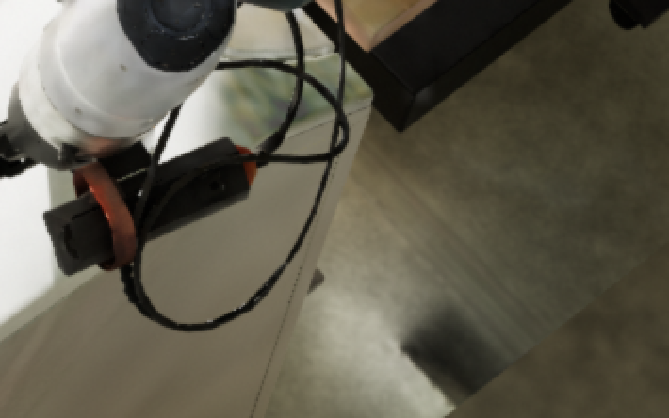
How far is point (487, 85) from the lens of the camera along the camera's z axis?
2884 millimetres

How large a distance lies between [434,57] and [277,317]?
0.52 meters

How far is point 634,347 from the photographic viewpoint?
2750 millimetres

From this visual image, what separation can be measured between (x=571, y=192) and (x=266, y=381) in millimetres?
602

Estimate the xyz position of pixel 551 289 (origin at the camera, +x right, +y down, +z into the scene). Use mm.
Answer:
(273, 101, 2767)

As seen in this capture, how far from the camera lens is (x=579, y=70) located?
2917 millimetres

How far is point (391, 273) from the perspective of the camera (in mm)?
2741

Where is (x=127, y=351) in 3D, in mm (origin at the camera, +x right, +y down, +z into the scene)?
(-183, 126, 1937)

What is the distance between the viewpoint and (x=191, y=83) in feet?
4.03

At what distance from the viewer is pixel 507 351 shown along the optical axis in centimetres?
272.0

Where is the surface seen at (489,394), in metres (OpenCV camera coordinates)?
(0.189, 0.227, 2.690)

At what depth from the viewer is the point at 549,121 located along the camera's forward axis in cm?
287.5

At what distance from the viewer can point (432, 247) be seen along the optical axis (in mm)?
2766

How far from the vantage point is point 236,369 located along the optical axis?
227.8cm
